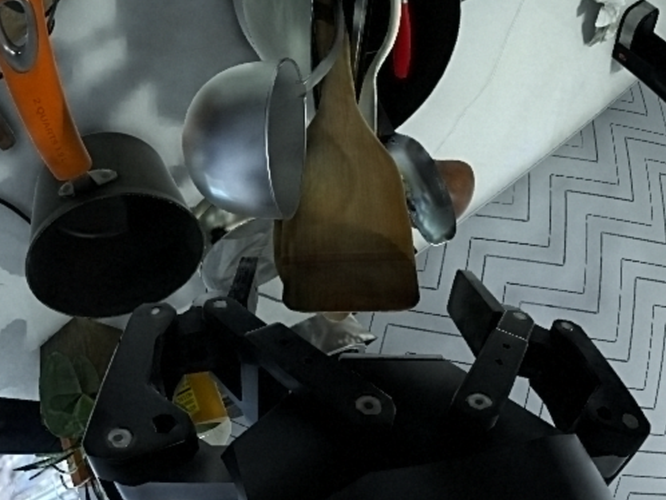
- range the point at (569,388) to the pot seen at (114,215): 17.3 inches
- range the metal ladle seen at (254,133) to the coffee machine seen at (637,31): 37.9 inches
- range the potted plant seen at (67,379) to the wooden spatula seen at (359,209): 16.5 inches
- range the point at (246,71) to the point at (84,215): 13.3 inches
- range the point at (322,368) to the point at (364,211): 4.2 inches
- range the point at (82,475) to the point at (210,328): 25.2 inches
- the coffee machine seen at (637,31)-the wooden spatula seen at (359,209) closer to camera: the wooden spatula
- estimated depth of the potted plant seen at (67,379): 14.2 inches
